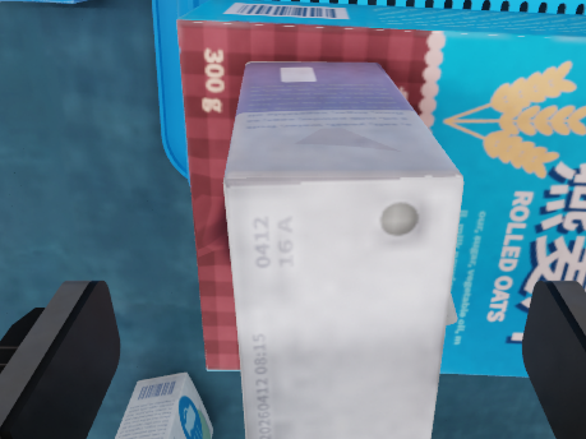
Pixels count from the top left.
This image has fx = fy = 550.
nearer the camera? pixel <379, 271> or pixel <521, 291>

pixel <379, 271>

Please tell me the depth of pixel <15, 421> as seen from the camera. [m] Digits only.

0.081

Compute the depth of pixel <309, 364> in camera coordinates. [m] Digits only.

0.108

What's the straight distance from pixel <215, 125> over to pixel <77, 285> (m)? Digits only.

0.085

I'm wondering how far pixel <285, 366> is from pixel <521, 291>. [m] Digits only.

0.131

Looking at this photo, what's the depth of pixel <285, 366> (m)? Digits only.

0.108

